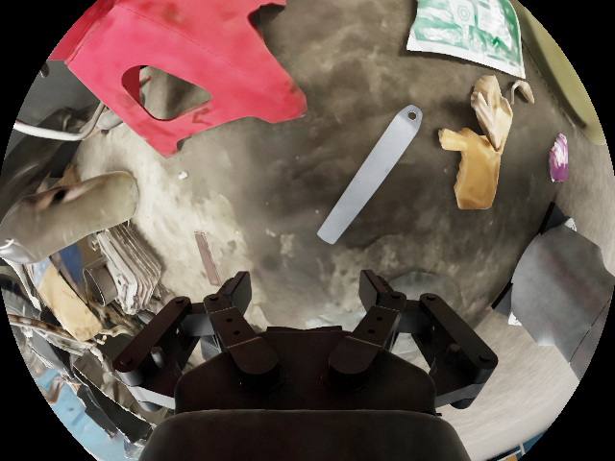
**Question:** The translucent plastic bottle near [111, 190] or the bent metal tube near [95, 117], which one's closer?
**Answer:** bent metal tube

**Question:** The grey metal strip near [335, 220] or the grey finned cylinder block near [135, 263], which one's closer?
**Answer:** grey metal strip

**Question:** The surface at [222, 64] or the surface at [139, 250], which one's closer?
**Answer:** surface at [222, 64]

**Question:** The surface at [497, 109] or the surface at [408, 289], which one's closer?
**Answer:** surface at [497, 109]

